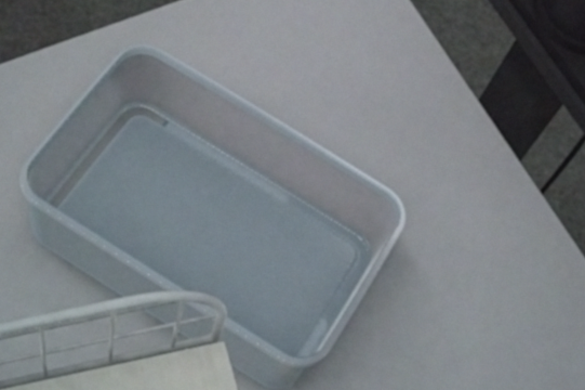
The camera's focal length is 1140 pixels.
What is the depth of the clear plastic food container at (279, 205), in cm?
64.1
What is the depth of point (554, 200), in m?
1.491
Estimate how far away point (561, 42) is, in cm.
76.3
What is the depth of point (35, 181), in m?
0.632
